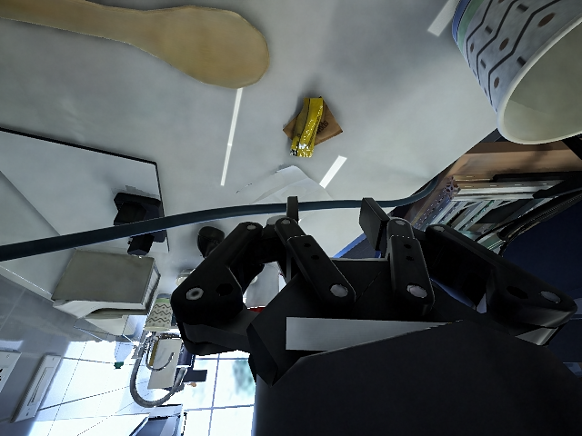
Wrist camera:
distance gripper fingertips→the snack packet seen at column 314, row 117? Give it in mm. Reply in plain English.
Looks like 118 millimeters.

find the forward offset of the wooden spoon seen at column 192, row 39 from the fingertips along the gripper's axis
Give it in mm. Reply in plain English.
87 millimeters forward.

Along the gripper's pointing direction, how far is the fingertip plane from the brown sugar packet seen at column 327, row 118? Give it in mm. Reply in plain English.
The brown sugar packet seen at column 327, row 118 is 121 millimeters ahead.

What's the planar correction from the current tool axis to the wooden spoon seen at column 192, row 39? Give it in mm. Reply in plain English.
The alignment correction needed for the wooden spoon seen at column 192, row 39 in the gripper's frame is 111 millimeters left and 115 millimeters up.

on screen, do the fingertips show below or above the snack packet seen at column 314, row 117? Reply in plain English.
The fingertips appear below the snack packet seen at column 314, row 117 in the picture.

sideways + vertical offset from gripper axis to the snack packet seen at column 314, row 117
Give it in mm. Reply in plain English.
In gripper coordinates, pointing the fingers straight at the snack packet seen at column 314, row 117 calls for a shift of 4 millimeters left and 53 millimeters up.

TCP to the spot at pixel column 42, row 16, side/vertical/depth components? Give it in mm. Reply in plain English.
The move is 220 millimeters left, 127 millimeters up and 74 millimeters forward.

